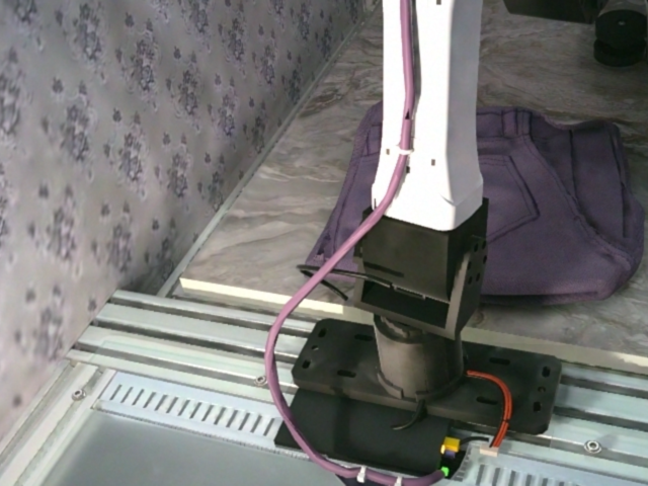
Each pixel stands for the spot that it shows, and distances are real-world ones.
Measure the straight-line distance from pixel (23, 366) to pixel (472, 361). approx. 36.6 centimeters
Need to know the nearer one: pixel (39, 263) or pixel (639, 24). pixel (39, 263)
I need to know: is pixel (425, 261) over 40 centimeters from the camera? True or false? true
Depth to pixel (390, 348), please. approx. 62.6 centimeters
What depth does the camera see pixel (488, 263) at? approx. 73.7 centimeters
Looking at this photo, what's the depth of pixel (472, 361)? approx. 66.8 centimeters
